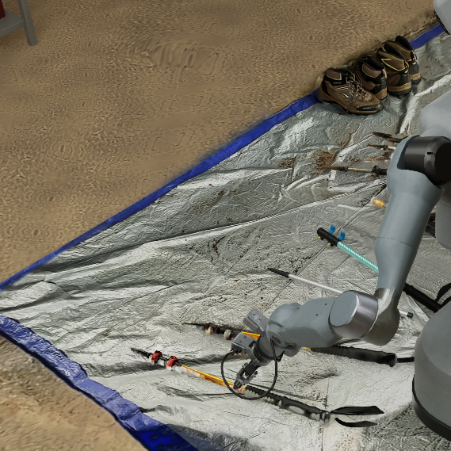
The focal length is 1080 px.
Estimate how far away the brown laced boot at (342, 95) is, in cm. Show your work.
Actual size ≈ 22.8 cm
Edges: (317, 78), (371, 115)
Apparent size = √((371 − 317)² + (115 − 78)²) = 65 px
Distance from the camera = focal length × actual size / apparent size = 1080 × 22.8 / 65 = 378.8 cm
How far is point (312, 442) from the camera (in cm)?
261.9
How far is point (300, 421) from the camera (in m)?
2.68
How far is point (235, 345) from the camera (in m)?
2.61
